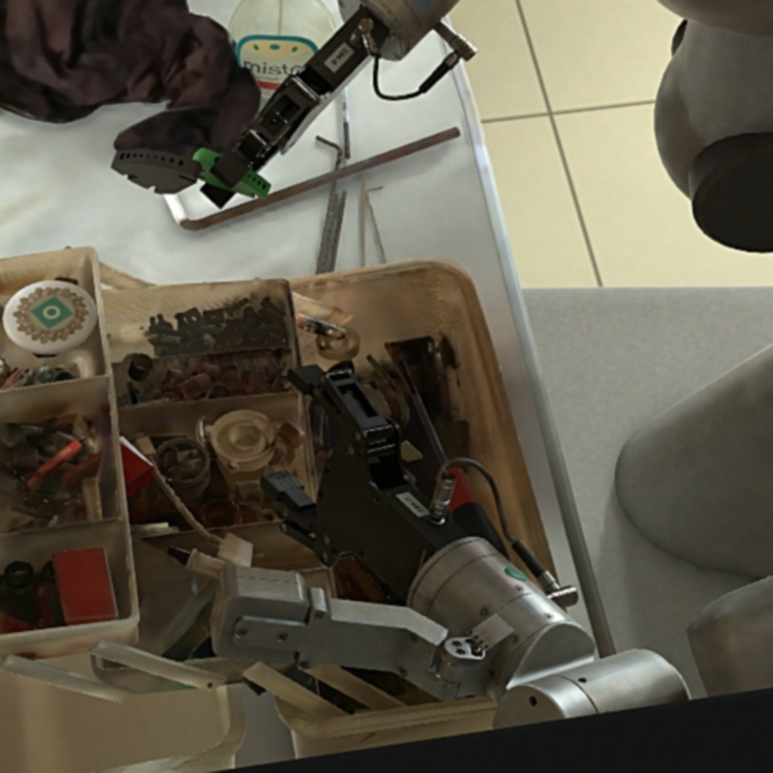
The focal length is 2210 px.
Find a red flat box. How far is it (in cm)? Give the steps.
Pixel: (79, 593)
Endpoints: (59, 591), (111, 580)
Size in the image = sqrt((111 - 59)^2 + (591 - 580)^2) = 53 px
True size ≈ 3.0 cm
Distance = focal length * true size / size in the image = 2210 * 3.0 / 53 = 125.1 cm
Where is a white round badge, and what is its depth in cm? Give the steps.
Pixel: (61, 305)
Endpoints: (2, 317), (96, 317)
Size in the image = 96 - 2 = 94 px
True size ≈ 5.9 cm
Distance = focal length * true size / size in the image = 2210 * 5.9 / 94 = 138.7 cm
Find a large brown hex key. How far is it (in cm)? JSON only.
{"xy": [424, 142], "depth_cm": 171.1}
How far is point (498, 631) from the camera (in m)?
1.091
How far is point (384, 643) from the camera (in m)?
1.091
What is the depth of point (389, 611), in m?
1.096
